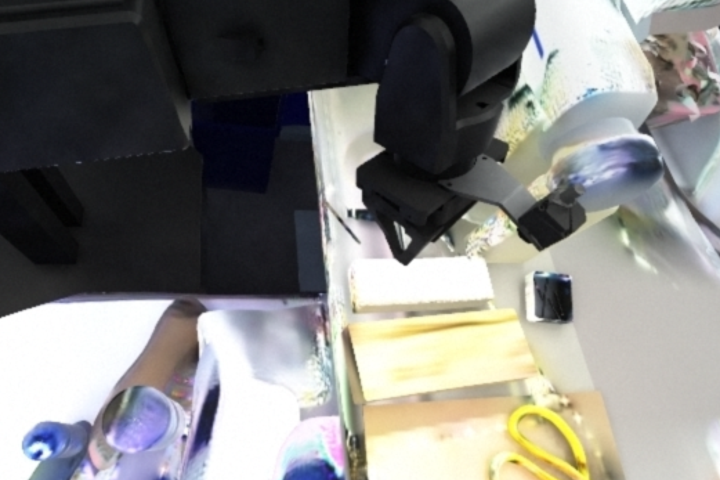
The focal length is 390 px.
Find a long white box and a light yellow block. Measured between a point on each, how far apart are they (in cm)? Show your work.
Long white box: at (431, 284), depth: about 41.0 cm
Light yellow block: at (405, 349), depth: about 37.2 cm
Offset in the image plane: about 7.1 cm
Depth offset = 41.0 - 37.2 = 3.8 cm
Distance = sqrt(offset in the image plane^2 + depth offset^2) = sqrt(7.1^2 + 3.8^2) = 8.1 cm
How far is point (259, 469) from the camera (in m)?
0.44
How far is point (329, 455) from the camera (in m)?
0.43
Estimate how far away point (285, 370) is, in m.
0.48
